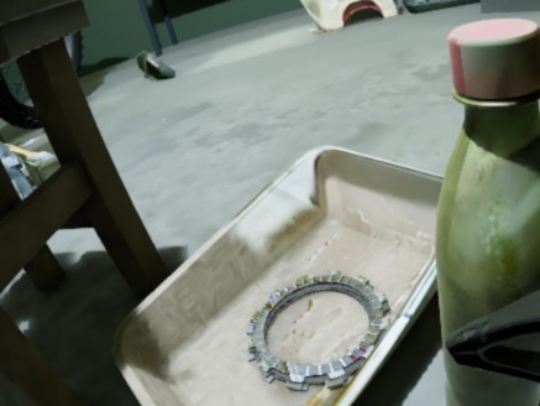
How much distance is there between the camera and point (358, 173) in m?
0.412

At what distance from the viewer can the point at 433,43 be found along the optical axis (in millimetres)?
960

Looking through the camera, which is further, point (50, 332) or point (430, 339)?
point (50, 332)

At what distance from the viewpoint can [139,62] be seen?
1.624 metres

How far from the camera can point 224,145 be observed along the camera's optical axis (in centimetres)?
76.2

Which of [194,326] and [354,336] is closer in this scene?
[354,336]

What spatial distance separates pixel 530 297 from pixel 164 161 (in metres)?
0.740

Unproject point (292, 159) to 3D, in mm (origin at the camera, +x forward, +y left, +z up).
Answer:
(632, -34, 66)

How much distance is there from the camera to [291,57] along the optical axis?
1238 mm

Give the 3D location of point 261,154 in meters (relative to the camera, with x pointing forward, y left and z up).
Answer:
(0.681, 0.014, 0.079)

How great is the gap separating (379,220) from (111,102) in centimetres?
135.5

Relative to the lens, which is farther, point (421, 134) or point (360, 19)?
point (360, 19)

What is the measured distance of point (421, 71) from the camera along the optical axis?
80.5 centimetres

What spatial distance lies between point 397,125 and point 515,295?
0.533m

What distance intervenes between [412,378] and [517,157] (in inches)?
8.58

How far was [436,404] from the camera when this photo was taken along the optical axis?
25.0 centimetres

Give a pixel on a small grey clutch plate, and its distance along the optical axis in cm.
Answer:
(294, 375), 29.8 cm

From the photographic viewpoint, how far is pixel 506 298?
0.128 metres
